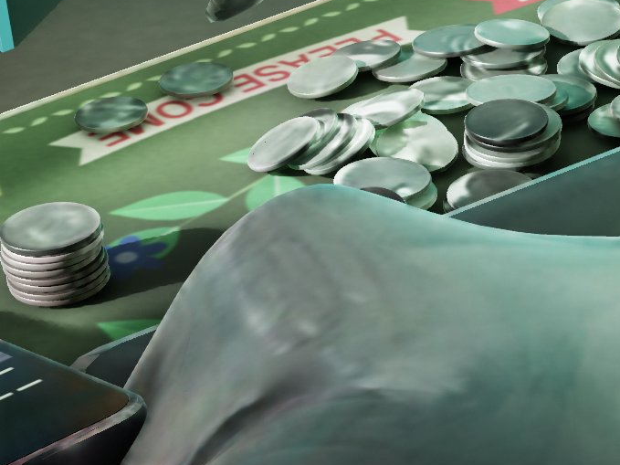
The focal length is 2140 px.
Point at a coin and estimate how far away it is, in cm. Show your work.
Position in the image: (497, 128)
Edge pixels: (465, 121), (548, 121)
Apparent size = 548 − 465 = 83 px
Physical size ≈ 2.2 cm
Depth = focal length × physical size / apparent size = 2140 × 2.2 / 83 = 56.7 cm
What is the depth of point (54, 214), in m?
0.527
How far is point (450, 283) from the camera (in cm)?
37.5
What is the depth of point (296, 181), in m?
0.568
